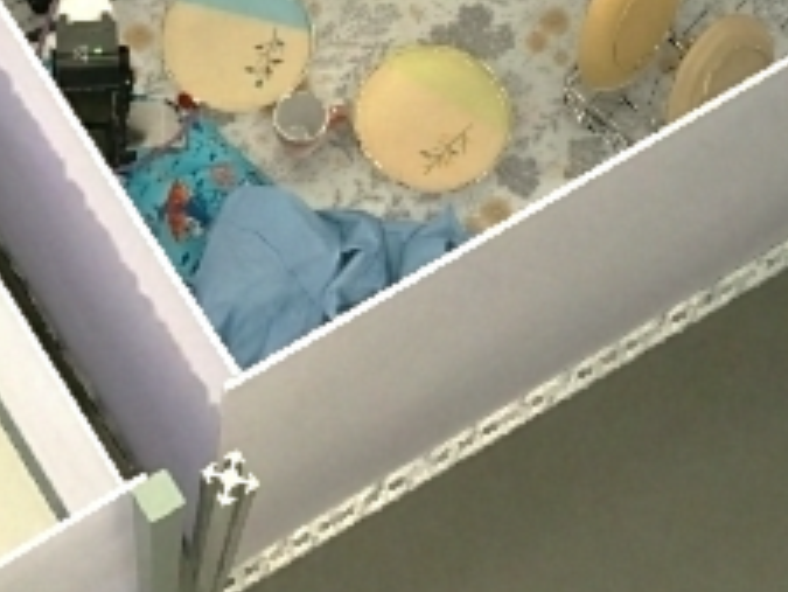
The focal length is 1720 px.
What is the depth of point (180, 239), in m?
2.167
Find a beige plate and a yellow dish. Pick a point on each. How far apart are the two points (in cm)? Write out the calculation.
Beige plate: at (418, 141), depth ≈ 225.8 cm
Yellow dish: at (649, 12), depth ≈ 217.9 cm
Gap across the image ≈ 32.1 cm
Depth gap = 225.8 − 217.9 = 7.9 cm
Distance = √(gap across the image² + depth gap²) = √(32.1² + 7.9²) = 33.1 cm
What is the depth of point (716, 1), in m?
2.320
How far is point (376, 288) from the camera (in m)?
2.168
